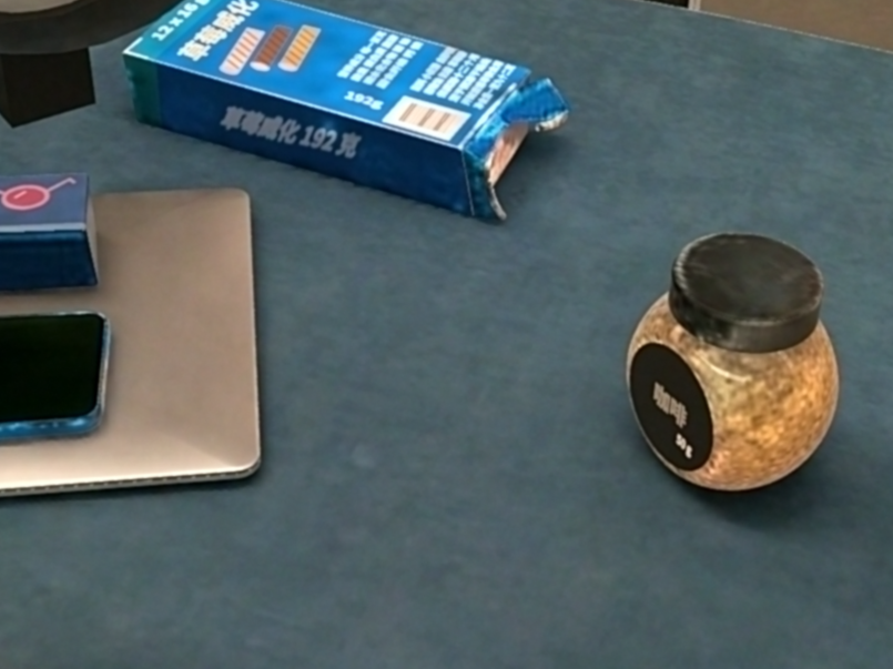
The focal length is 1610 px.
- Looking at this photo, what's the depth of the blue cookie box at 245,52?
A) 477.5 cm
B) 158.0 cm
C) 90.9 cm
D) 274.7 cm
- C)
- What is the true length of the blue cookie box at 245,52, not its size in pixels?
A) 10.7 cm
B) 22.4 cm
- B)
